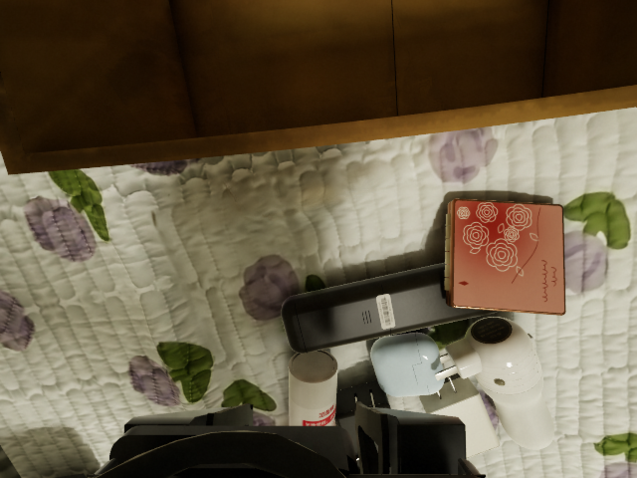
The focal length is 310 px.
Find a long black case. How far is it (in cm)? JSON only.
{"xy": [389, 296], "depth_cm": 20.6}
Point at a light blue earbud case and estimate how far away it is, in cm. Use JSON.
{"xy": [410, 361], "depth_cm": 22.7}
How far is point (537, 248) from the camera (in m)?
0.20
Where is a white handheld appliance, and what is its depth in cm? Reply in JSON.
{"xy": [521, 382], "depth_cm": 20.4}
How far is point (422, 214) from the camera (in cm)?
21.5
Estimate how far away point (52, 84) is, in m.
0.10
